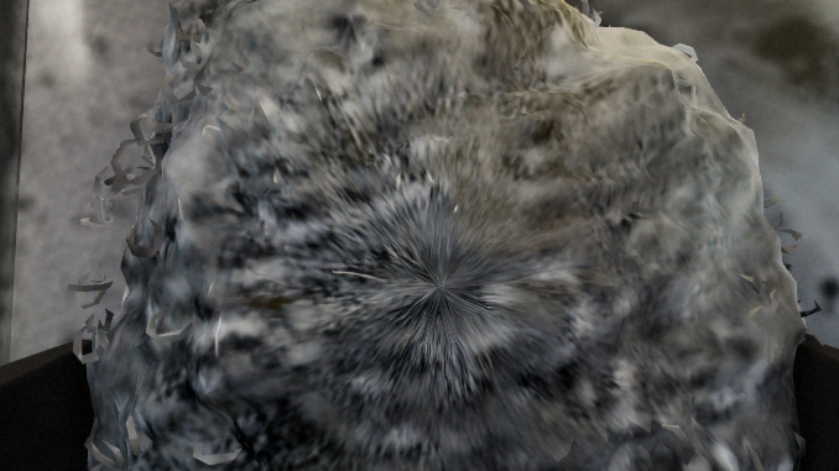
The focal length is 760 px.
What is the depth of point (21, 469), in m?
0.07
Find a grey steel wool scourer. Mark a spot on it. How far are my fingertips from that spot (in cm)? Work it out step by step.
Where the fingertips would meet: pixel (442, 387), depth ~ 8.4 cm
Grey steel wool scourer: pixel (459, 233), depth ~ 6.5 cm
Ahead = object depth - fingertip depth = 6.5 - 8.4 = -1.9 cm
Right of the fingertips ~ 0.1 cm
Down from the fingertips ~ -1.7 cm
Distance = sqrt(ahead**2 + right**2 + down**2) = sqrt((-1.9)**2 + 0.1**2 + (-1.7)**2) = 2.6 cm
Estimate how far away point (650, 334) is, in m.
0.07
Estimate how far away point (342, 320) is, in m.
0.07
